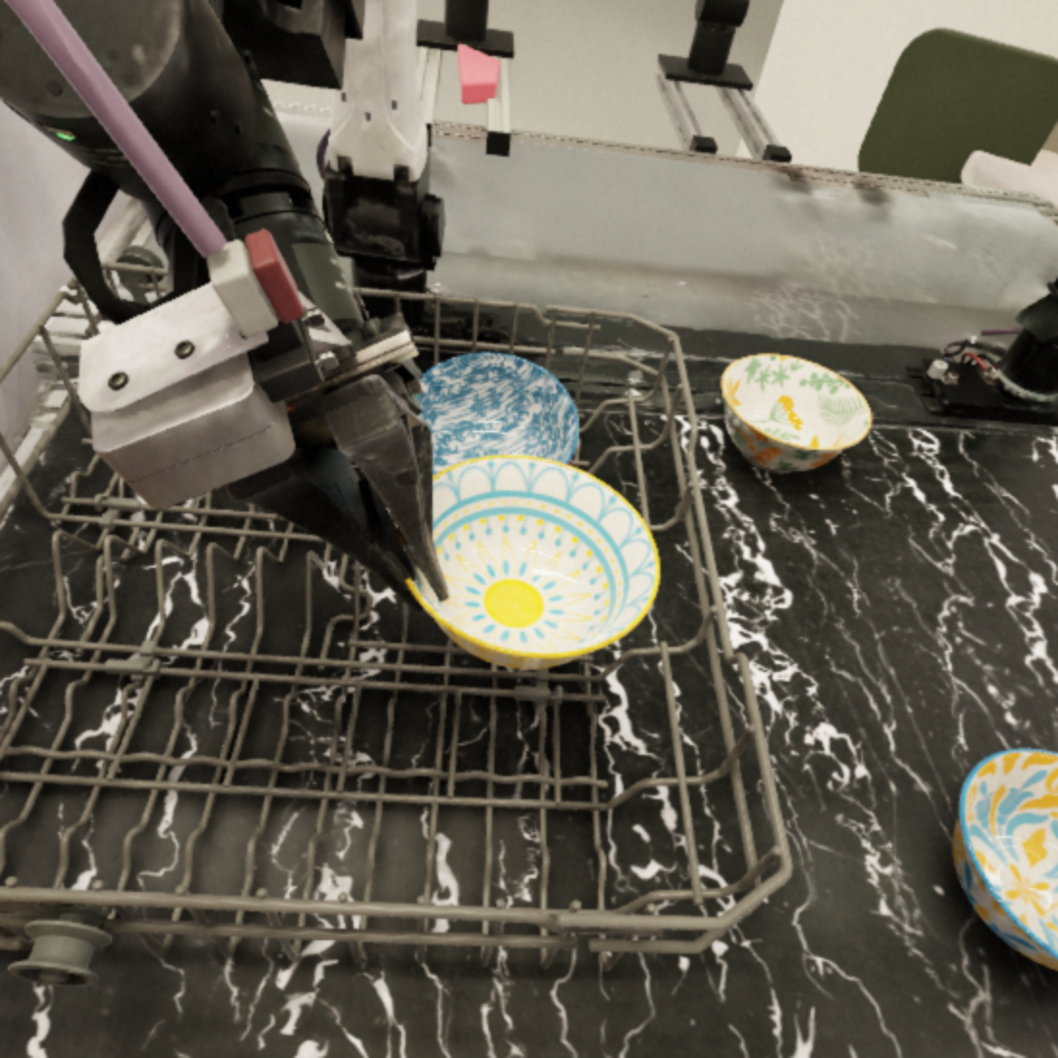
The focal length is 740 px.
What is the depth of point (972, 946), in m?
0.39
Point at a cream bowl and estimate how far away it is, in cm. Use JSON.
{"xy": [831, 412], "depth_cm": 62.1}
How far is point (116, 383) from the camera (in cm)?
17.7
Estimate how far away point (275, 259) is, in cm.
16.2
